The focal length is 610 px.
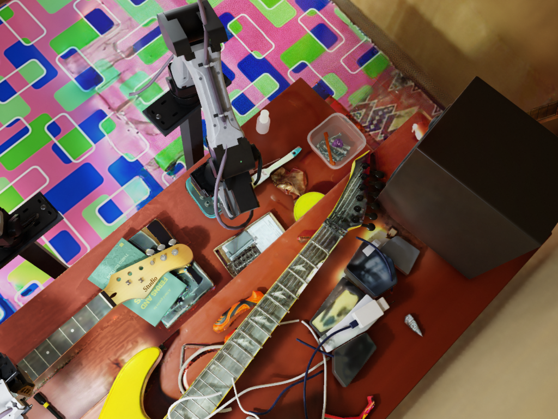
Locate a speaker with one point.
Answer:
(495, 212)

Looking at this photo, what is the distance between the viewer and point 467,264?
1069mm

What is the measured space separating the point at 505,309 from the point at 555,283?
142 millimetres

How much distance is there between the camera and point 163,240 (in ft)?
4.351

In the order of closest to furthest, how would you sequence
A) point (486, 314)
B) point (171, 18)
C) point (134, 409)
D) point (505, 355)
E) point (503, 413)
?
point (503, 413) → point (505, 355) → point (134, 409) → point (171, 18) → point (486, 314)

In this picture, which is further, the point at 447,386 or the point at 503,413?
the point at 447,386

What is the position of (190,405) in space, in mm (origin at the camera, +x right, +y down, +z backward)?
(-138, 306, -958)

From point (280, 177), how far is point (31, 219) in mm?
552

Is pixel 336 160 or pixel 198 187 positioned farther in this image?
pixel 336 160

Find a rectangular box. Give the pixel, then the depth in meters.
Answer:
(217, 251), 1.360 meters

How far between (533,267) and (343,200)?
0.435m

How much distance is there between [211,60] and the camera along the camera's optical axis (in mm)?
1028

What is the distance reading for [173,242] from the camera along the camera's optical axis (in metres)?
1.306

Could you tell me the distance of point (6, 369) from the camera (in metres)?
1.030

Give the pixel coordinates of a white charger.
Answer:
[375,309]

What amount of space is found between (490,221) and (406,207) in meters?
0.181

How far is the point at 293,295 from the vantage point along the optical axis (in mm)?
1021

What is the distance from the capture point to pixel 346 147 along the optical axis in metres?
1.443

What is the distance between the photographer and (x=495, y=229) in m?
0.912

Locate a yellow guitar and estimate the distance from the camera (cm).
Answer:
(286, 293), 102.1 cm

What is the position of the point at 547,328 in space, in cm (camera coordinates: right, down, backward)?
(37.3, 16.5, -85.1)
